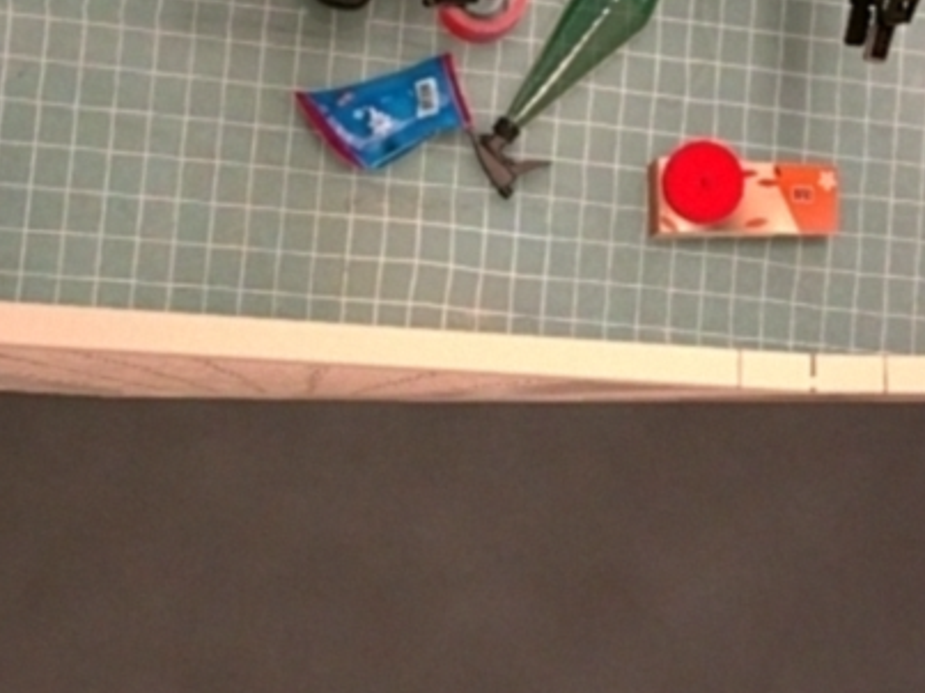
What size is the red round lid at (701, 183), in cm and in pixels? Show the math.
Real size ≈ 9.7 cm
Edge pixels: (674, 211), (732, 153)
Size in pixels = √((732 - 674)² + (211 - 153)²) = 82 px
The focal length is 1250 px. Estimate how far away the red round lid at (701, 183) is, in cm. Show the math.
Depth = focal length × real size / size in pixels = 1250 × 9.7 / 82 = 147.9 cm
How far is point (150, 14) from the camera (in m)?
1.40
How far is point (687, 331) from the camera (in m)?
1.49
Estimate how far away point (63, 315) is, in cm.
44.0
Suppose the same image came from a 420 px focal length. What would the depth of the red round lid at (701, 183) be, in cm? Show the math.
Depth = focal length × real size / size in pixels = 420 × 9.7 / 82 = 49.7 cm
